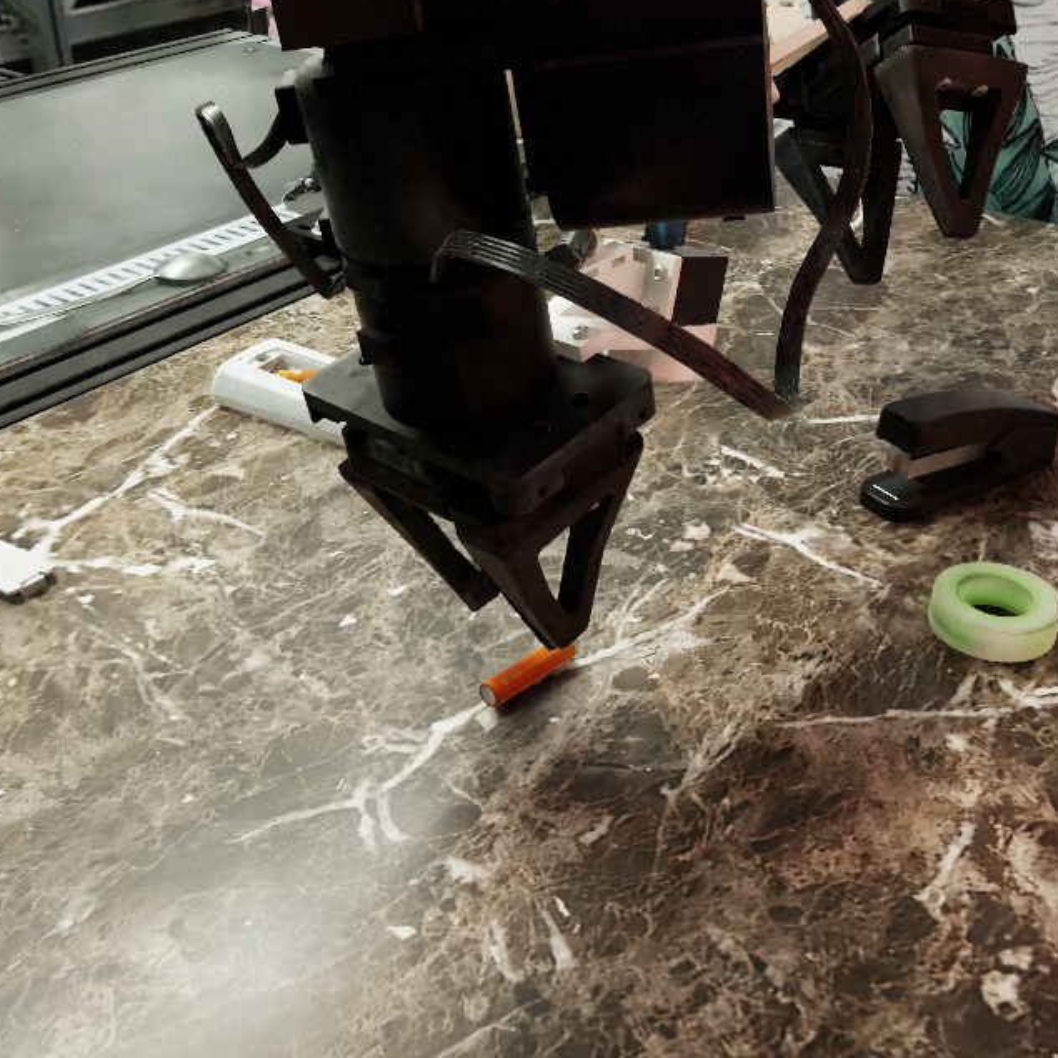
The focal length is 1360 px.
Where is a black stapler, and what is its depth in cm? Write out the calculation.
Pixel: (937, 445)
Opposite edges: (932, 391), (975, 496)
Size in the image = sqrt((975 - 932)**2 + (496 - 391)**2) = 113 px
Real size ~ 5.3 cm
Distance = focal length * real size / size in the image = 1360 * 5.3 / 113 = 63.8 cm
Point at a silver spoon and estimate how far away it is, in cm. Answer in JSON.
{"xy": [194, 265], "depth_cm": 84.3}
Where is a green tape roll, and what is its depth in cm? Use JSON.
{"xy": [948, 587], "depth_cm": 53.9}
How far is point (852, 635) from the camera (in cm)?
53.9
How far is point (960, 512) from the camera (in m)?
0.616
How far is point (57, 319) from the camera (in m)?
0.799
